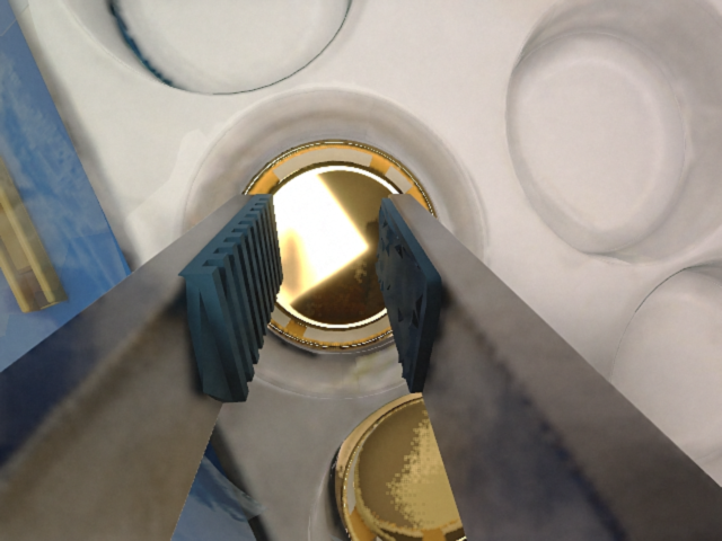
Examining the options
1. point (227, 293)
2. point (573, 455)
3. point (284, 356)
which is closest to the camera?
point (573, 455)

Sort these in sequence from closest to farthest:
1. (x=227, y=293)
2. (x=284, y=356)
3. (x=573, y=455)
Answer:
(x=573, y=455), (x=227, y=293), (x=284, y=356)

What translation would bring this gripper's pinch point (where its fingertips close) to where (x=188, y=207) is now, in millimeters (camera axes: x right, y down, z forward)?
(-38, -9, 1)

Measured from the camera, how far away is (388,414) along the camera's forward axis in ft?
0.295

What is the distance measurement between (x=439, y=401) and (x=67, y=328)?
42 millimetres

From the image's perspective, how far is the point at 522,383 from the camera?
0.022 m

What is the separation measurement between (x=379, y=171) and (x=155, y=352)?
0.083 meters

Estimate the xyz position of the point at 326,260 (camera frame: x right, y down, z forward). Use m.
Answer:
(-0.012, -0.003, 0.096)

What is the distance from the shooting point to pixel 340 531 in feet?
0.332

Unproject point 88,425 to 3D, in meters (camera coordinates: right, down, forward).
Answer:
(-0.020, 0.012, 0.021)

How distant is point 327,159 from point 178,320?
0.233 ft

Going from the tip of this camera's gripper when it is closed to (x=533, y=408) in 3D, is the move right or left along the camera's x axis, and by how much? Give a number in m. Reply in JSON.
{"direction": "right", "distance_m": 0.021}

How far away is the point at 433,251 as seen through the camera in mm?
43

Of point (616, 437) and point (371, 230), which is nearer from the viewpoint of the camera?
point (616, 437)

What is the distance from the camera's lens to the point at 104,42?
3.09 inches

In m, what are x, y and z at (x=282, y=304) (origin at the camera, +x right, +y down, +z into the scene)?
(-0.026, 0.011, 0.096)

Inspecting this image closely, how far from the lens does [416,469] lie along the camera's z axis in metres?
0.101

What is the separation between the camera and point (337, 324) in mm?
97

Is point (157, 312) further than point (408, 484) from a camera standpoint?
No

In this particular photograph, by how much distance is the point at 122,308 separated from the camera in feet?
0.096

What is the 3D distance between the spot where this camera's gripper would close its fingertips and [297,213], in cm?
2.4

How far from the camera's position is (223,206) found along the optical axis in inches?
2.39

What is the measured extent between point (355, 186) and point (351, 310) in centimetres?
4.2

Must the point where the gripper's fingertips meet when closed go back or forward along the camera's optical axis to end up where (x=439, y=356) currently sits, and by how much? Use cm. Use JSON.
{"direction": "back", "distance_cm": 3.8}

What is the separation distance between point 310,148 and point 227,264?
0.189 feet

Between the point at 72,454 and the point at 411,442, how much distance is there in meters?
0.101

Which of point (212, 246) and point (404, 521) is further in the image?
point (404, 521)
